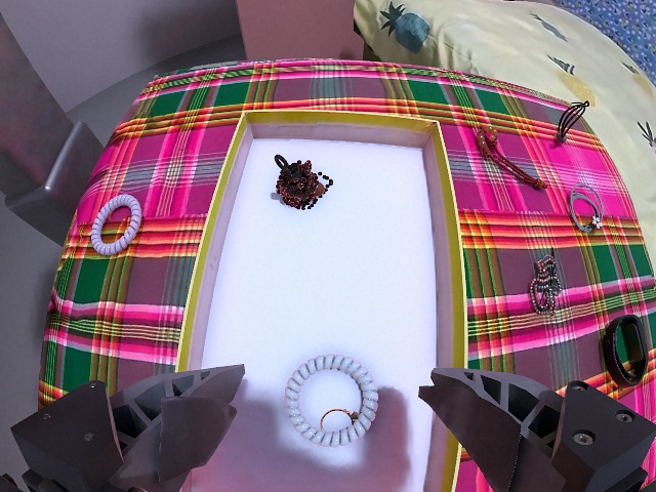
What distance is the dark beaded accessory at x=291, y=180 from the camera at?
[a] 85.7 centimetres
[b] 19.9 centimetres
[c] 41.3 centimetres
b
What distance is the spiral hair tie at x=362, y=371 from the camera at?
[a] 8.1 centimetres
[b] 15.8 centimetres
[c] 30.8 centimetres
b
What distance is the spot at pixel x=192, y=1 from the camera at?
[a] 77.4 centimetres
[b] 52.5 centimetres
[c] 114.0 centimetres
[d] 167.8 centimetres
c
What distance is the black wristband at x=640, y=353 from the camera at?
[a] 14.5 centimetres
[b] 39.3 centimetres
[c] 64.6 centimetres
[d] 23.9 centimetres
a
What distance is the black hair tie at x=559, y=137 from the camera at?
[a] 24.7 centimetres
[b] 14.4 centimetres
a
